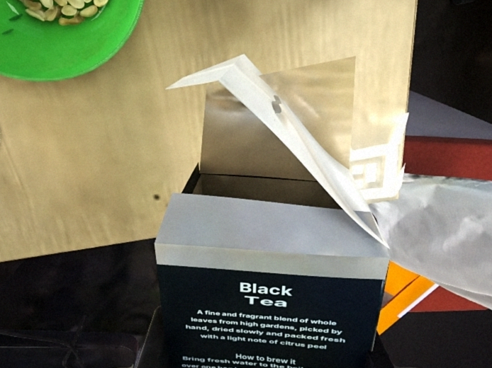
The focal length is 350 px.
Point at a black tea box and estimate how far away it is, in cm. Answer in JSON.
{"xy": [255, 245], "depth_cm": 10.2}
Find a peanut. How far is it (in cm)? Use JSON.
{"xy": [62, 1], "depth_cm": 27.8}
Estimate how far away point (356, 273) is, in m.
0.101
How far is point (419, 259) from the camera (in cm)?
51.2
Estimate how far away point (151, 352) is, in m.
0.110
